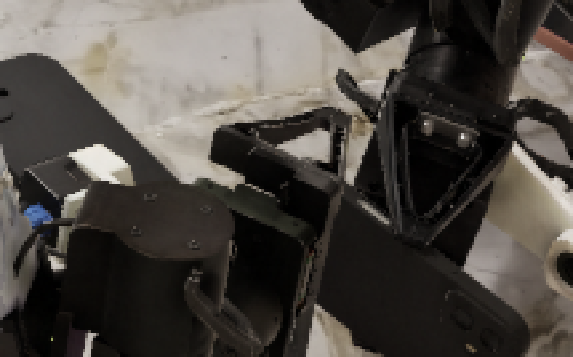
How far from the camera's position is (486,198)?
2.622 meters

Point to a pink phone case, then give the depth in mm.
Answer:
[563,51], 2889 mm

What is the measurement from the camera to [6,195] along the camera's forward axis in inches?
91.93

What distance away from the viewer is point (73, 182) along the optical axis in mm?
2470

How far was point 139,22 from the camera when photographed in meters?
2.865

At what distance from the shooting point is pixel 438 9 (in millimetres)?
2645

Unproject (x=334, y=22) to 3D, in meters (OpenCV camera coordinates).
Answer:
(0.025, -0.081, 2.704)

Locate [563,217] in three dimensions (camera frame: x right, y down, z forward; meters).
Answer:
(0.139, 0.019, 2.619)

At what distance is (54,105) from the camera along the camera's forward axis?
2778mm

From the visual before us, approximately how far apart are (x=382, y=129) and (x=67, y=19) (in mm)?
329

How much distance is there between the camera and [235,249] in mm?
2330

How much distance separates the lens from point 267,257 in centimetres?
242.1

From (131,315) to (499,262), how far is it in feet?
1.492
